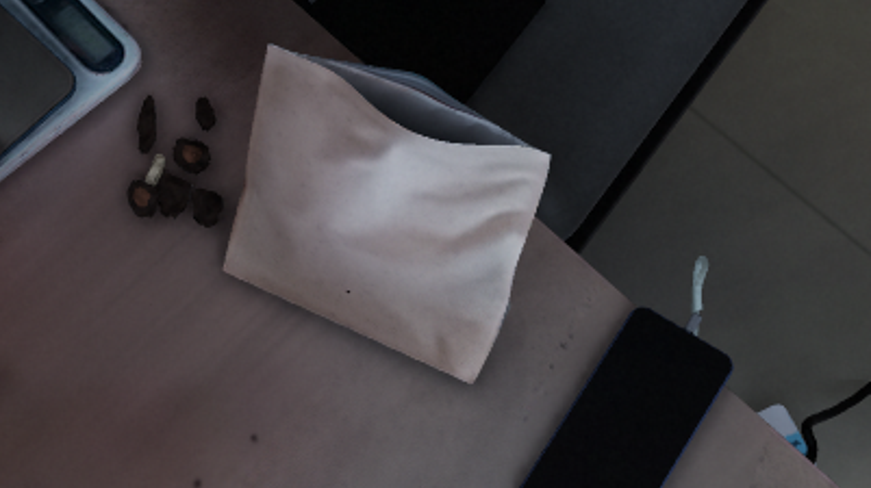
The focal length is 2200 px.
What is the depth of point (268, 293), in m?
1.436
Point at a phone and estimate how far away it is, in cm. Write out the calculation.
Position in the image: (648, 358)
Edges: (573, 401), (675, 463)
Size in the image = √((675 - 573)² + (463 - 401)²) = 119 px
Real size ≈ 7.3 cm
Depth = focal length · real size / size in the image = 2200 · 7.3 / 119 = 135.0 cm
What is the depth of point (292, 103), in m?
1.289
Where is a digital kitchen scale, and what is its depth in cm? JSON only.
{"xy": [59, 42], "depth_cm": 149.7}
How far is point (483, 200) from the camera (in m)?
1.265
